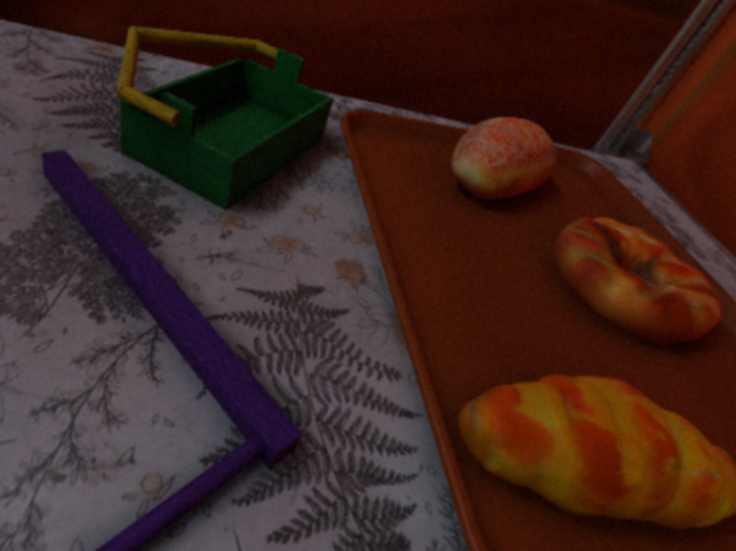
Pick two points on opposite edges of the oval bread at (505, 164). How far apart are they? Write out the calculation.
Physical size: about 6.5 cm
Edges: (488, 118), (517, 194)
Size in pixels = sqrt((517 - 488)^2 + (194 - 118)^2) = 81 px
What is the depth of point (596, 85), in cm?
55.6
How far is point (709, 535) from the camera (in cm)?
21.7
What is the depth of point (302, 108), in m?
0.386
